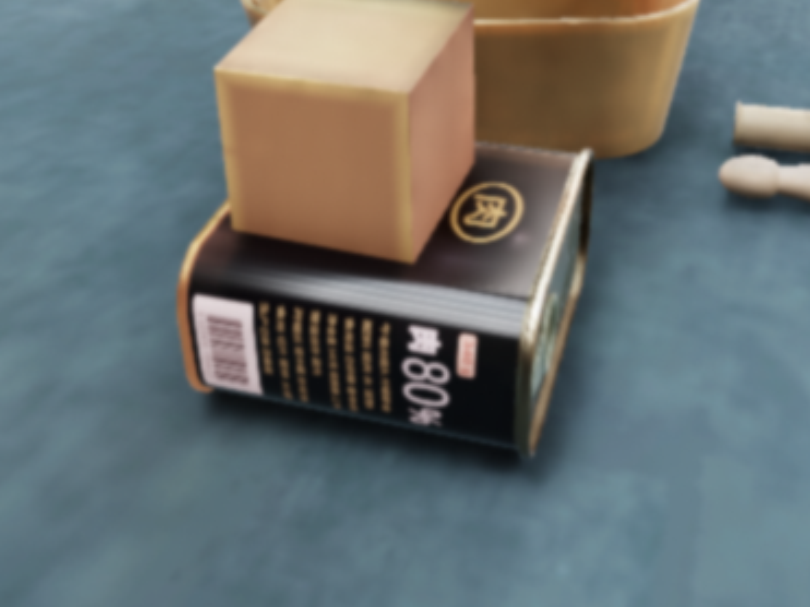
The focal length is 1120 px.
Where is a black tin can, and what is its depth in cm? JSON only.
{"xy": [455, 326], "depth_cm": 26.2}
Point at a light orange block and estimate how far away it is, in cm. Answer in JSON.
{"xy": [354, 169], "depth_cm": 26.7}
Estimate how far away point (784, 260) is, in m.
0.350
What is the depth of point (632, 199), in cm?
38.4
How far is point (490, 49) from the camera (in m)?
0.382
